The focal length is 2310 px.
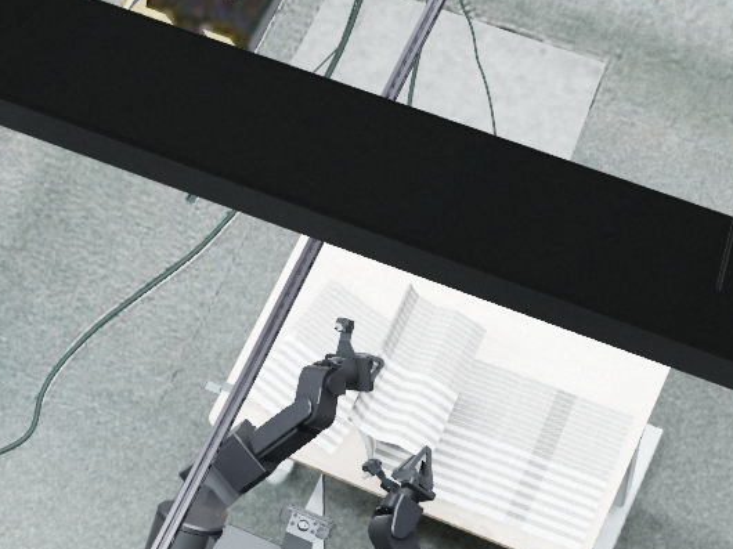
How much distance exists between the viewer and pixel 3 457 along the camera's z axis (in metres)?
5.25

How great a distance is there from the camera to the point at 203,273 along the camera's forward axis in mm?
5441

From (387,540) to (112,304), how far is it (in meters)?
1.39

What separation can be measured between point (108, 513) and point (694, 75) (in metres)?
1.76

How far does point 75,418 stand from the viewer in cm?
529.0

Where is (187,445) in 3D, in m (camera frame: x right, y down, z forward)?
(-0.407, 0.390, 5.251)

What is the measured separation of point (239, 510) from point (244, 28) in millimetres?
1262

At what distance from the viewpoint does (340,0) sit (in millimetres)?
5756

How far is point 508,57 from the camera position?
18.594 feet

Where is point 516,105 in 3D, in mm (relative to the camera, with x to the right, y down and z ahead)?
(360, -405, 5608)

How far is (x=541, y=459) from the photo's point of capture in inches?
178.53

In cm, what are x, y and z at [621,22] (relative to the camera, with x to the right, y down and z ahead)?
(62.0, -61.3, 569.9)

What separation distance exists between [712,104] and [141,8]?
141.8 centimetres

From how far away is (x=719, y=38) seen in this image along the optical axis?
223.26 inches

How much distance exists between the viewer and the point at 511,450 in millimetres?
4542

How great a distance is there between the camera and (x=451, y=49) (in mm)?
5683
